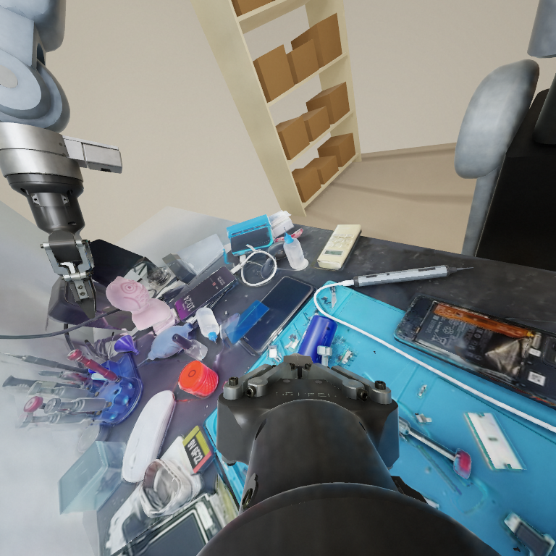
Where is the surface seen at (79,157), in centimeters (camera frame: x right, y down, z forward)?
(-27.3, -16.5, 28.1)

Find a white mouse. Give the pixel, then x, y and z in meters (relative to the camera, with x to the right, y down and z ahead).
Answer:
(142, 444), at (-0.192, 0.236, 0.291)

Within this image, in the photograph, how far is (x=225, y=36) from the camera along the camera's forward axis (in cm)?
123.0

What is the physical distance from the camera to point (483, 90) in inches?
10.74

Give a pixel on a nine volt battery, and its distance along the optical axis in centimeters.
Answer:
(197, 439), 27.1 centimeters

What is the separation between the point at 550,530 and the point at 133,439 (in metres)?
0.441

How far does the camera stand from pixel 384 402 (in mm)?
101

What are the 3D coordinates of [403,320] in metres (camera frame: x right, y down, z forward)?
(0.167, 0.056, 0.273)

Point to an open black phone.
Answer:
(464,331)

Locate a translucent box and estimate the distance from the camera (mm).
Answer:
(107,470), 274 mm

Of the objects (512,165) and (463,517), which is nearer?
(463,517)

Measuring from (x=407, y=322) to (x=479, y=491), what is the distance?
0.507 ft

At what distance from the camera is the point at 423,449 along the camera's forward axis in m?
0.197

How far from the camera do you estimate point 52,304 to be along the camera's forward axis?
1.431 feet

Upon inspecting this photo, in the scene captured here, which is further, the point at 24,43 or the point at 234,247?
the point at 234,247

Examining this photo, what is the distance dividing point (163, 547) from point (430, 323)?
360 mm

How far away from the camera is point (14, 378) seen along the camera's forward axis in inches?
12.95

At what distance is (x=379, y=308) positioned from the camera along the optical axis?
1.005 ft

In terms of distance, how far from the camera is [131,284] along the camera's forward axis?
0.415m

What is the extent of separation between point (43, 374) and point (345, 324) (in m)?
0.511

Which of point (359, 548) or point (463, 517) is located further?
point (463, 517)
